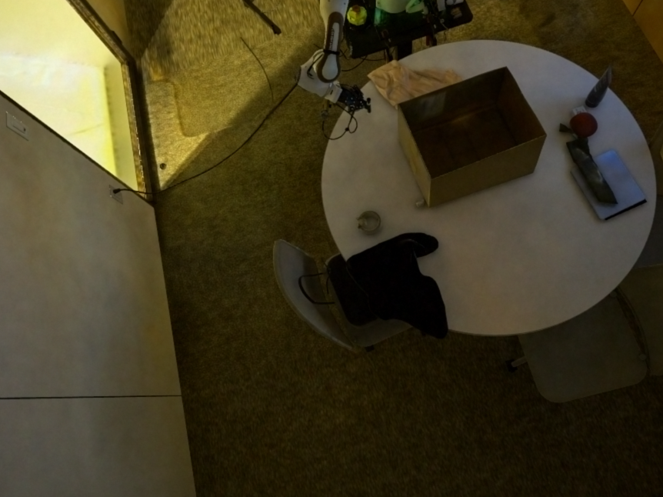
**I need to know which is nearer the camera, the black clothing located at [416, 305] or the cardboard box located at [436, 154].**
The black clothing.

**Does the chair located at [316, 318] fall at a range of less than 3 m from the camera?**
Yes.

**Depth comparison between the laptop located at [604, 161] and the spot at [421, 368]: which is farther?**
The spot at [421, 368].

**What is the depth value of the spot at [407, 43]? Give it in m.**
2.39 m.

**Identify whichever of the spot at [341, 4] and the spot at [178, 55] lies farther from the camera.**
The spot at [178, 55].

